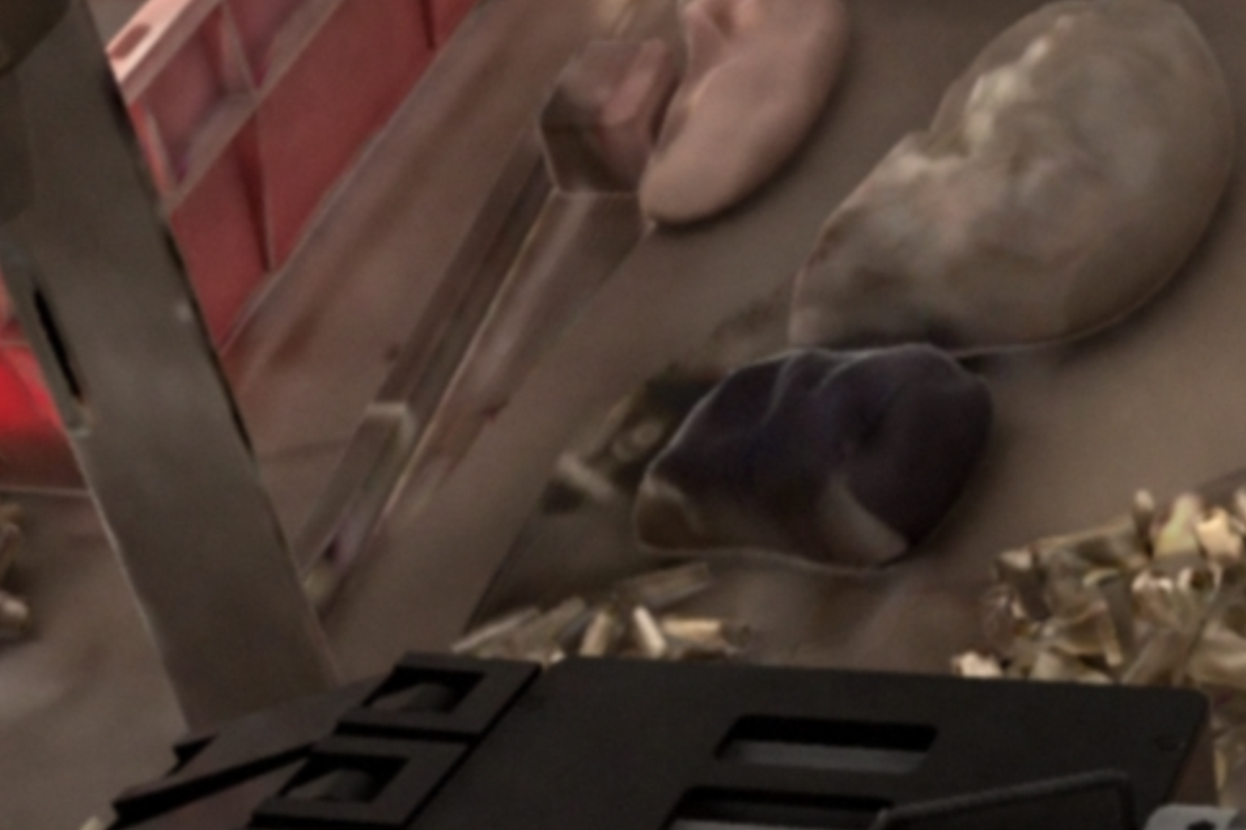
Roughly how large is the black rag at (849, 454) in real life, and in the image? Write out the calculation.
Physical size ≈ 8.7 cm
Edge pixels: (676, 438), (978, 466)
Size in pixels = √((978 − 676)² + (466 − 438)²) = 303 px
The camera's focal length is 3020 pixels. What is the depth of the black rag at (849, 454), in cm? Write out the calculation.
Distance from the camera = focal length × physical size ÷ size in pixels = 3020 × 8.7 ÷ 303 = 86.7 cm
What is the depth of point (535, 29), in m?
1.13
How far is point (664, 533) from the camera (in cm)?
84.4
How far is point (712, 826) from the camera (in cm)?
53.2
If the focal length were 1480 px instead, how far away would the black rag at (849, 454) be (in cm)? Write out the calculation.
Distance from the camera = focal length × physical size ÷ size in pixels = 1480 × 8.7 ÷ 303 = 42.5 cm
